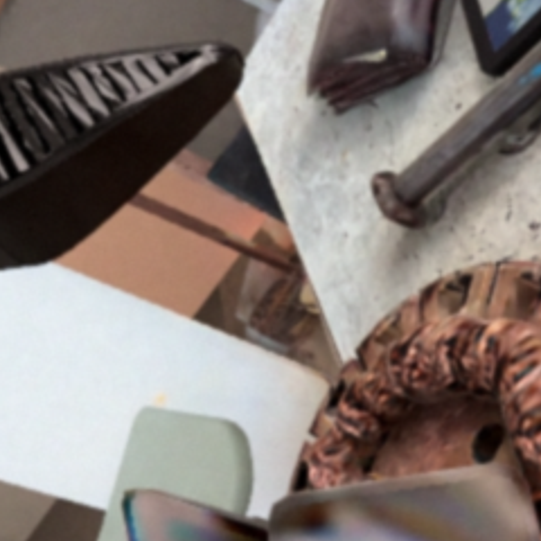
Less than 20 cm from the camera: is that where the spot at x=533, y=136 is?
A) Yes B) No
B
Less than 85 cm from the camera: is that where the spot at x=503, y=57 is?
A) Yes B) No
A
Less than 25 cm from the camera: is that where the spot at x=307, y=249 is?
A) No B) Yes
A
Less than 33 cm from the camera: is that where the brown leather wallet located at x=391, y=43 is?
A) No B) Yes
A
